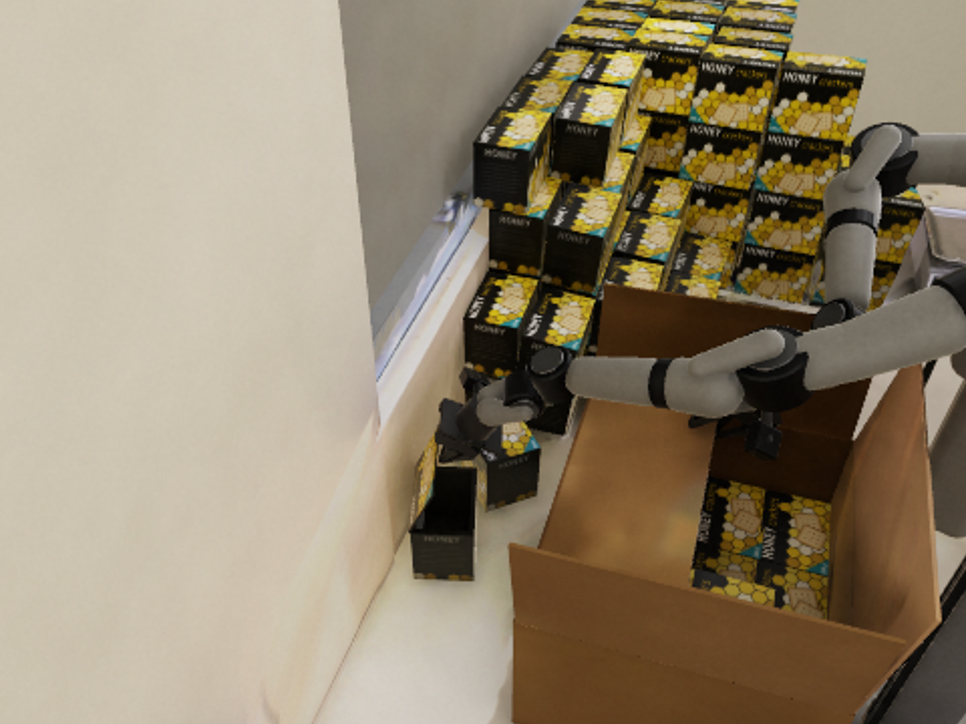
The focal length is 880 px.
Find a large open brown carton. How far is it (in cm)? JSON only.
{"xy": [574, 608], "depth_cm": 99.6}
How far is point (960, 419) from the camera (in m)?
1.163
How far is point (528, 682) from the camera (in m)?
1.165
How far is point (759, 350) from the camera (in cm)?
100.1
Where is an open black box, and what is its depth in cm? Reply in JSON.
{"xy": [433, 556], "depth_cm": 139.6}
